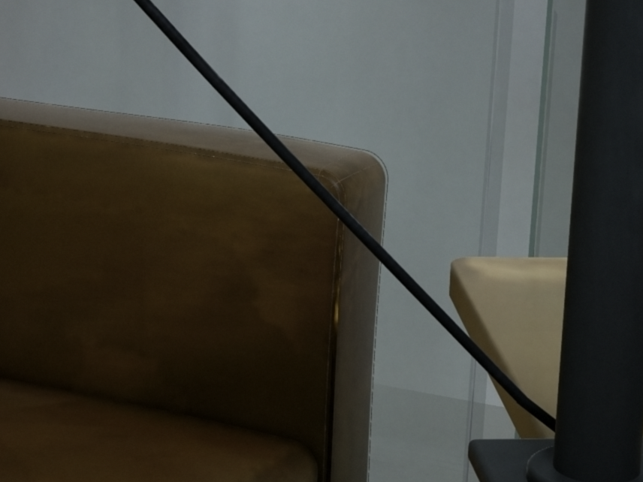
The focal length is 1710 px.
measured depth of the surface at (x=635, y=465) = 2 feet.
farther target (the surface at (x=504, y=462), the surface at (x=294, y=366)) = The surface at (x=294, y=366).
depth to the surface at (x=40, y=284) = 5 feet.
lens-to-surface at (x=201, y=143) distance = 5 feet.
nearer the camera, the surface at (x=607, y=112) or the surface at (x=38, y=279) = The surface at (x=607, y=112).
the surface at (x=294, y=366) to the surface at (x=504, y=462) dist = 3 feet.
